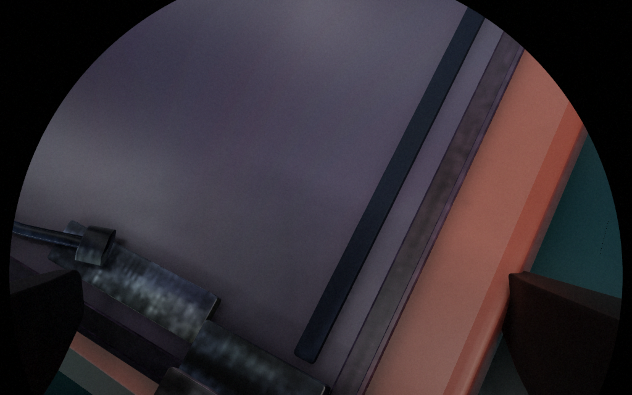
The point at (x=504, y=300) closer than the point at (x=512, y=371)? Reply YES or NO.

YES.

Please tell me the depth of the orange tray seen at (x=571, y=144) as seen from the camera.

12.1 centimetres.

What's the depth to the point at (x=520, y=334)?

10.7 centimetres.

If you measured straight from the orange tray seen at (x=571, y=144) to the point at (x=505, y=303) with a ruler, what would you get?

3.7 centimetres.

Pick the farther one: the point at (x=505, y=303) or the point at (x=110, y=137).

The point at (x=110, y=137).

